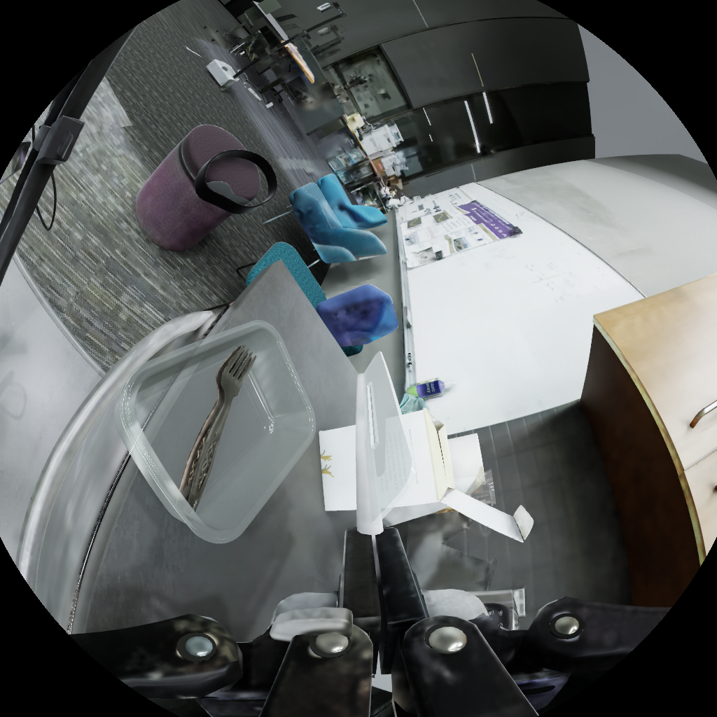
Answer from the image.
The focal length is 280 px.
<question>point (106, 462) or the black curved band at pixel (223, 201) nearer to camera
[A] point (106, 462) [B] the black curved band at pixel (223, 201)</question>
<answer>A</answer>
<question>Which of the white open cardboard box at pixel (421, 490) or point (158, 534) is the shorter distance from the camera?
[A] the white open cardboard box at pixel (421, 490) [B] point (158, 534)</question>
<answer>B</answer>
<question>Tell me the distance from the camera to the dark fork at pixel (209, 458).
[A] 56 centimetres [B] 33 centimetres [C] 11 centimetres [D] 19 centimetres</question>
<answer>D</answer>
<question>Estimate the distance from the camera to point (452, 285).
[A] 151 centimetres [B] 74 centimetres [C] 106 centimetres [D] 216 centimetres</question>
<answer>A</answer>
